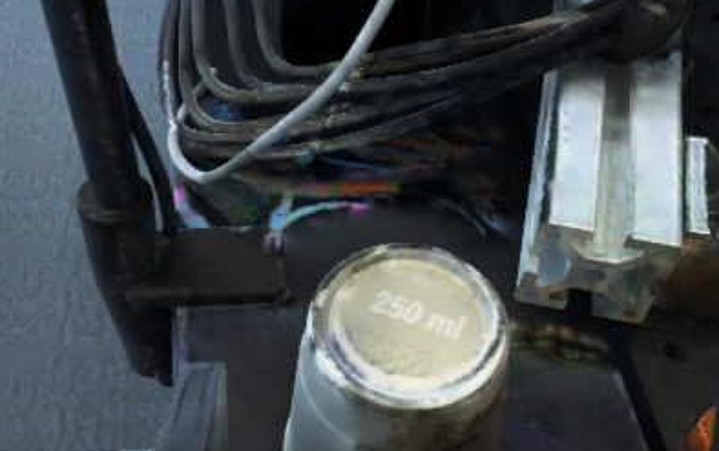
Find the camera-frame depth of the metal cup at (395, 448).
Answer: Somewhere near 8.2 inches.
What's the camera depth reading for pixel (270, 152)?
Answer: Somewhere near 12.8 inches.
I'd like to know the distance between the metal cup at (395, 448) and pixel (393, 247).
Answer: approx 2.0 inches
